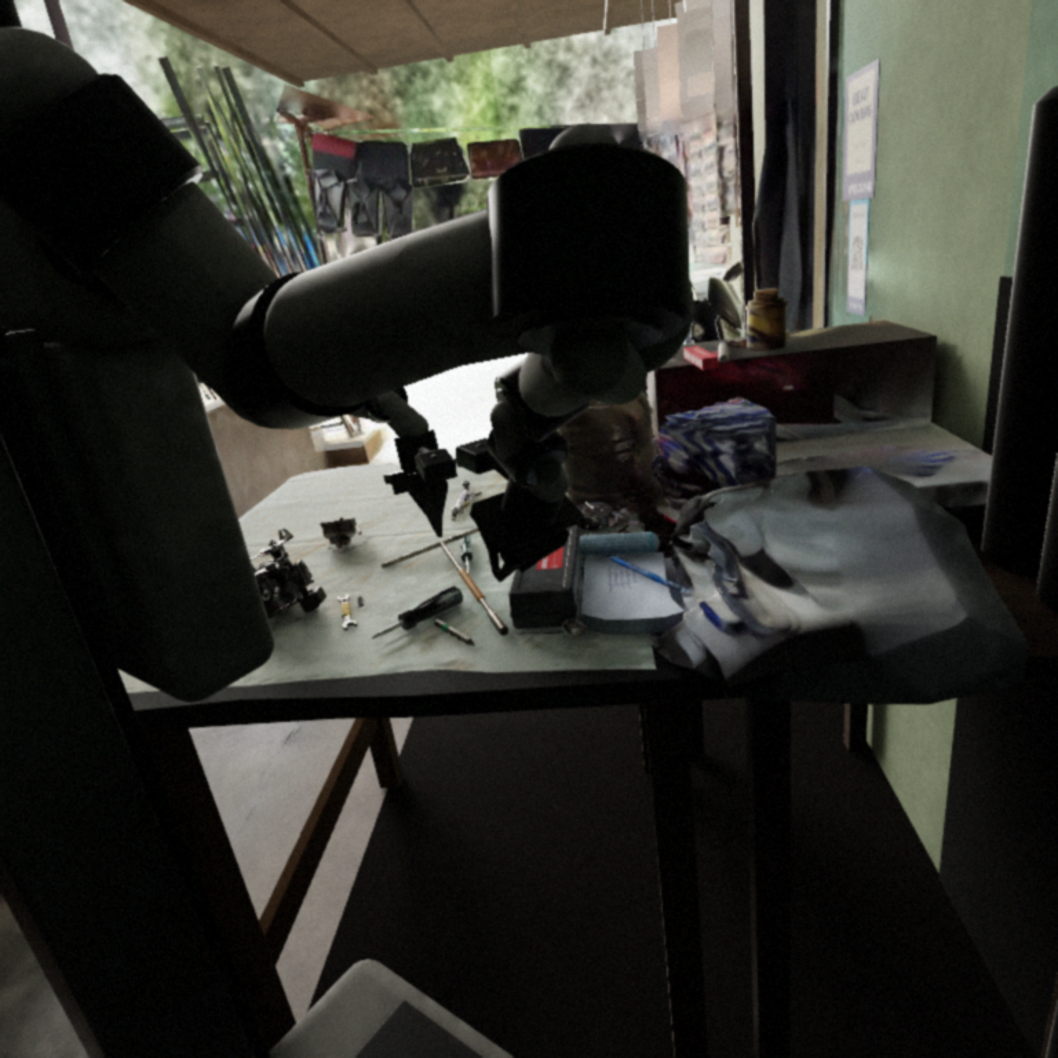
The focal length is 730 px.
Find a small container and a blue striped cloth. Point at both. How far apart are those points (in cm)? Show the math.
Small container: pixel (763, 317), depth ≈ 123.8 cm
Blue striped cloth: pixel (730, 431), depth ≈ 98.7 cm
Difference across the image ≈ 25.9 cm
Depth difference = 123.8 - 98.7 = 25.1 cm
Distance = √(difference across the image² + depth difference²) = √(25.9² + 25.1²) = 36.1 cm
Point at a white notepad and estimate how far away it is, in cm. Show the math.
Position in the image: (637, 612)
Opposite edges: (583, 595), (670, 595)
Span in pixels = 670 - 583 = 87 px
Actual span ≈ 10.6 cm
Distance = focal length × actual span / span in pixels = 730 × 10.6 / 87 = 88.9 cm
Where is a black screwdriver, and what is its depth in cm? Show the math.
Position in the image: (445, 597)
Opposite edges: (372, 639), (461, 592)
Span in pixels = √((461 - 372)² + (639 - 592)²) = 101 px
Actual span ≈ 13.0 cm
Distance = focal length × actual span / span in pixels = 730 × 13.0 / 101 = 94.0 cm
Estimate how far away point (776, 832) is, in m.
0.832
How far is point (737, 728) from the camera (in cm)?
189.7
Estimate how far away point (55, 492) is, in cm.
51.5
